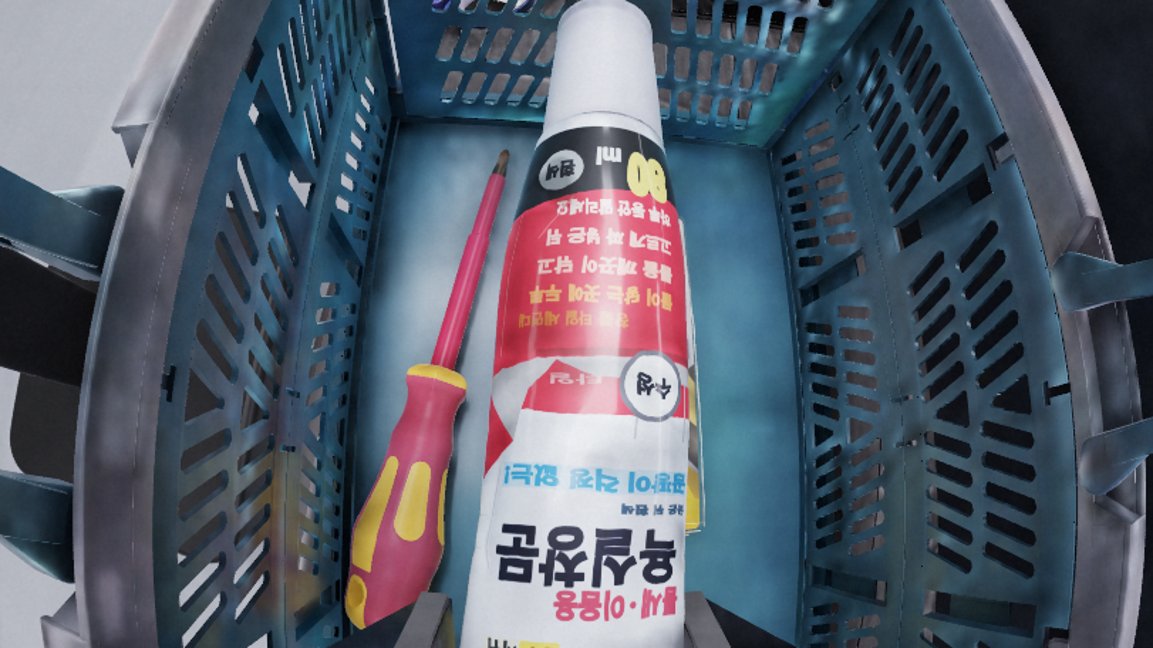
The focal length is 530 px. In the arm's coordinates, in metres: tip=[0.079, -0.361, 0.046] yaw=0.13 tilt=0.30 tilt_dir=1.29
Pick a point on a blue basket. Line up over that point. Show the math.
Blue basket: pixel (744, 267)
Where the gripper would land: (533, 568)
Gap right in the picture ≈ 0.093 m
Gap up in the picture ≈ 0.123 m
Picture right, in the arm's axes = (cos(yaw), sin(yaw)) = (cos(0.13), sin(0.13)) = (0.992, 0.130)
Picture up, in the arm's axes = (-sin(yaw), cos(yaw)) = (-0.130, 0.992)
Move = gap right × picture right + gap up × picture up = 0.093 × (0.992, 0.130) + 0.123 × (-0.130, 0.992) = (0.076, 0.134) m
Goal = tip + move = (0.079, -0.361) + (0.076, 0.134) = (0.155, -0.227) m
Length of the move = √(0.076² + 0.134²) = 0.154 m
Already lined up (within 0.02 m)? 0.154 ≥ 0.02, so no
